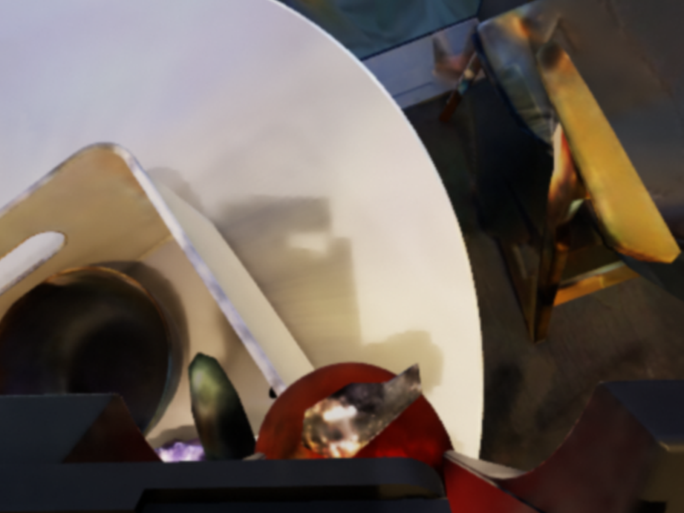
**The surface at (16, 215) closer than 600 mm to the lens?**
yes

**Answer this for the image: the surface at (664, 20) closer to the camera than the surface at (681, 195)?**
no

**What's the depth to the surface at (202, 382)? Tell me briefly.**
164 mm from the camera.

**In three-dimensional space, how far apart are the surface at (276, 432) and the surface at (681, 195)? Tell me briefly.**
~830 mm

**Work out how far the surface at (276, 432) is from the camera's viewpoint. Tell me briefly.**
Approximately 127 mm.

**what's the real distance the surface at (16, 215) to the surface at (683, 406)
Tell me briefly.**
Estimated: 347 mm.

